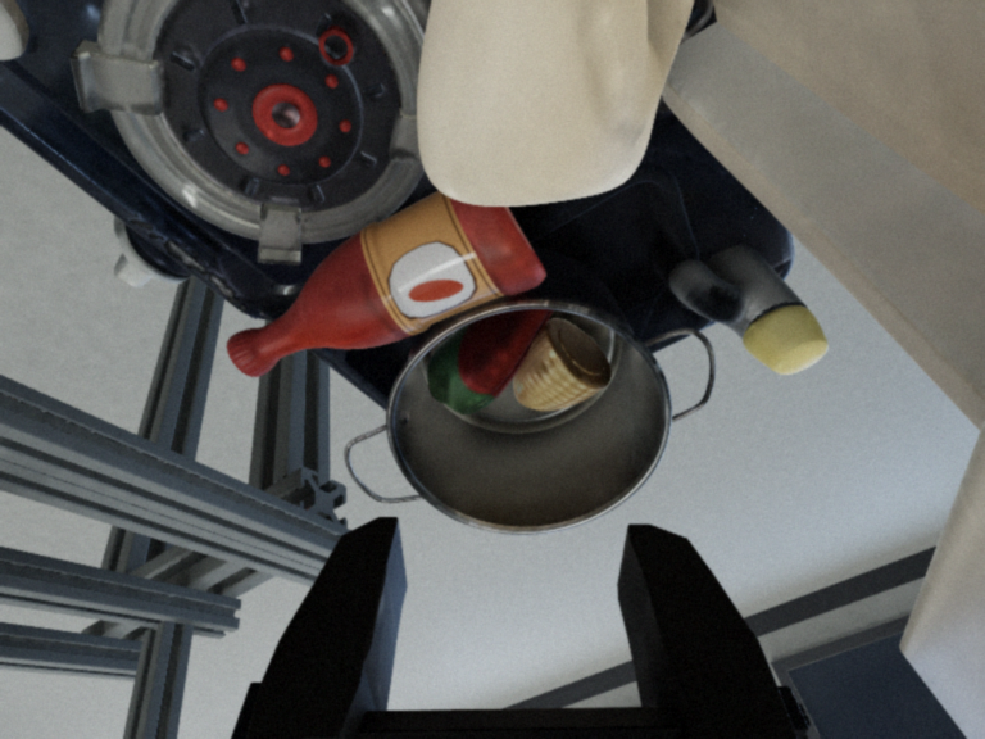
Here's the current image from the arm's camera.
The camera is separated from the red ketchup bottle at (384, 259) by 6 inches.
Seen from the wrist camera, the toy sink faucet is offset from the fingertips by 3 inches right.
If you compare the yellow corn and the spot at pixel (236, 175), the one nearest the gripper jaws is the yellow corn.
